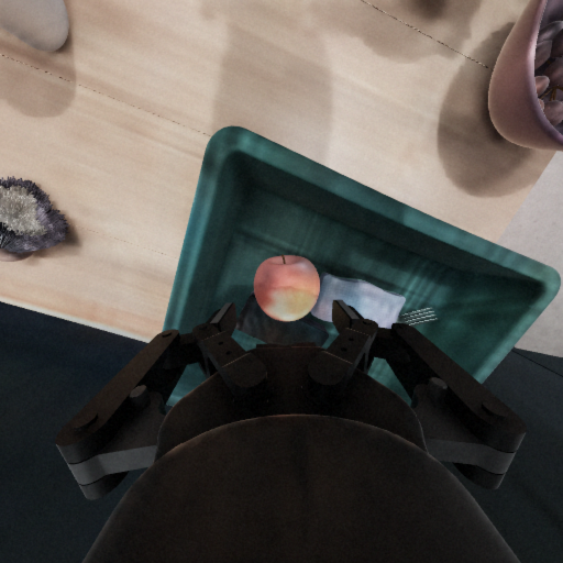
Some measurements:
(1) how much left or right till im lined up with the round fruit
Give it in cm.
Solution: Right by 0.8 cm.
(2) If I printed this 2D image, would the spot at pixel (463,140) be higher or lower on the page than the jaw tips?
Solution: Higher.
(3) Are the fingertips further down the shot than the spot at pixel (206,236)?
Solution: Yes.
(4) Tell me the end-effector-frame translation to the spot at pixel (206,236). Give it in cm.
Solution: Left by 6.8 cm, then up by 6.4 cm, then forward by 0.9 cm.
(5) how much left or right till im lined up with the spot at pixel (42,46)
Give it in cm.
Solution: Left by 23.3 cm.
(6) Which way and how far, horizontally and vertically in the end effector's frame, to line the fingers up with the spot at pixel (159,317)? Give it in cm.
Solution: Left by 17.9 cm, then down by 5.1 cm.
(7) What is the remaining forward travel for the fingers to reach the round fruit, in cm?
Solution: 1.2 cm.
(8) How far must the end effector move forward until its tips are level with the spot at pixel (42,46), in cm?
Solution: 7.6 cm.
